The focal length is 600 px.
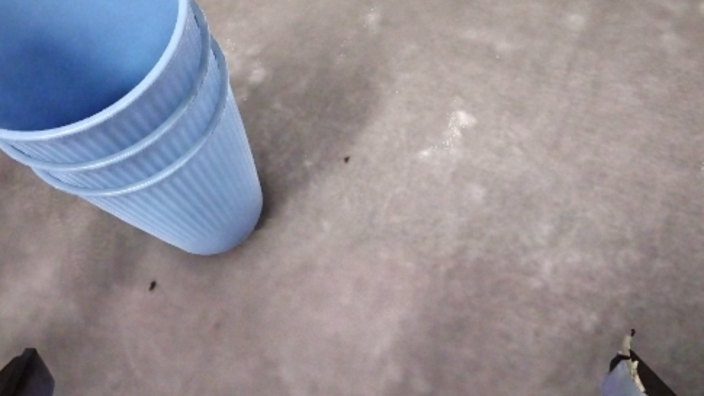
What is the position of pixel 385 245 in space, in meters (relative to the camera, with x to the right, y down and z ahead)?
(0.017, 0.024, 0.299)

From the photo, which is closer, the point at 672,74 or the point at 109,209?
the point at 109,209

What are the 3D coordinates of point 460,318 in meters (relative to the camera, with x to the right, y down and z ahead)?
(0.051, 0.057, 0.280)

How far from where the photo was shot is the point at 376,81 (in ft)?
1.12

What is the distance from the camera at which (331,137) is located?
329mm

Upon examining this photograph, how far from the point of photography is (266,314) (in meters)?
0.29

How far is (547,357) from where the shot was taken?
26.8cm

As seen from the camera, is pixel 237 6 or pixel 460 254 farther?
pixel 237 6

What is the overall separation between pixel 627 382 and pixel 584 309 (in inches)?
7.77

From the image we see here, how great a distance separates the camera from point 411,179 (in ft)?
1.02

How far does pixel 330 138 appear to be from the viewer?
32.8cm

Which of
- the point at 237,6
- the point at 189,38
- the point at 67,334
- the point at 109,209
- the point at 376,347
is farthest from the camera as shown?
the point at 237,6

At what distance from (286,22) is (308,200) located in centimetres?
12.1

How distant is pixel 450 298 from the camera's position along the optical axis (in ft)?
0.93

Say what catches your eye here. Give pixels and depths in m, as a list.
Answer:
- blue cup (131, 44): 0.247 m

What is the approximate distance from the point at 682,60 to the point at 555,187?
0.10 meters

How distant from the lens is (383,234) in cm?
30.2

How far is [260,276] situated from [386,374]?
0.08 meters
